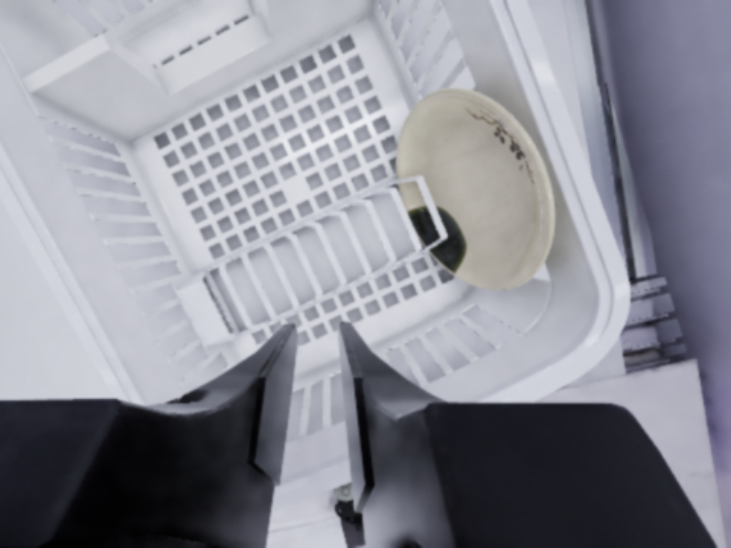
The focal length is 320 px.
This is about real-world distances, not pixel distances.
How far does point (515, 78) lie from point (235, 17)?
0.263 meters

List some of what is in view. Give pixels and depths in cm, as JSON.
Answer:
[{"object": "beige plate", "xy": [477, 207], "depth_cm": 26.0}, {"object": "white dish rack", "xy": [14, 64], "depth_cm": 19.2}]

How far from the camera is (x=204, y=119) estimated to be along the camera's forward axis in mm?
294

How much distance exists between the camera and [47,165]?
0.188 meters

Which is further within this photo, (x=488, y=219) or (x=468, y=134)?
(x=488, y=219)

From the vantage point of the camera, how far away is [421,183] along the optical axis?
279mm

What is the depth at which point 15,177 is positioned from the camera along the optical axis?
0.165m

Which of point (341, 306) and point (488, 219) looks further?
point (341, 306)

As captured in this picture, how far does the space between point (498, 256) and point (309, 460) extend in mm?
204

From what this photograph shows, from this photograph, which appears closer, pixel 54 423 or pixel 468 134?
pixel 54 423

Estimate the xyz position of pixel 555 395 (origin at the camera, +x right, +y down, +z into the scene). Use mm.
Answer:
(196, 129, 372)

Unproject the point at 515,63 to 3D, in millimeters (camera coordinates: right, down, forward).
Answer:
(79, -115, 187)

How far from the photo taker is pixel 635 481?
0.030 m

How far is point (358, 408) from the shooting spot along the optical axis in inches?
3.17

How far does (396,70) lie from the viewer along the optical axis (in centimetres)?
30.7

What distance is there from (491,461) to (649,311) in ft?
1.517

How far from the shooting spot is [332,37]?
0.980 ft

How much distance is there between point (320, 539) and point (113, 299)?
0.357 metres
